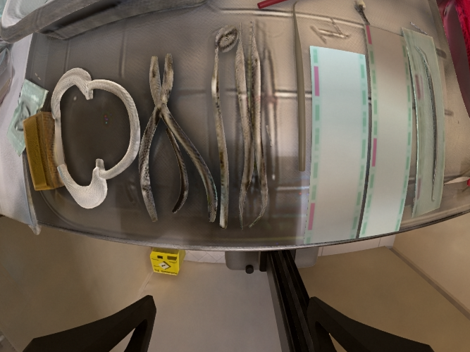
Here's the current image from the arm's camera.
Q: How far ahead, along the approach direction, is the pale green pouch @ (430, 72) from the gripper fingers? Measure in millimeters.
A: about 58 mm
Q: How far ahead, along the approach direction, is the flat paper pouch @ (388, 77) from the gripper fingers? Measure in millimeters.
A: about 62 mm
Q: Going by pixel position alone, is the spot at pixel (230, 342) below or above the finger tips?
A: below
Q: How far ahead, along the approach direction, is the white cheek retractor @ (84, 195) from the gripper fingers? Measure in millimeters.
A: about 53 mm
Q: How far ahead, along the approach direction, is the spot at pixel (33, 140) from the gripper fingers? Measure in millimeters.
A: about 45 mm
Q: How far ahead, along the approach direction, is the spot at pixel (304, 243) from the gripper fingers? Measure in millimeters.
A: about 60 mm
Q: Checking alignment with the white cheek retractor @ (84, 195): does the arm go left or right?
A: left
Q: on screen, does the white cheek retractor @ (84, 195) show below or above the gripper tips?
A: above
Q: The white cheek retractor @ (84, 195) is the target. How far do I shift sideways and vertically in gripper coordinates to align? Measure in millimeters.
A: 122 mm left, 47 mm up
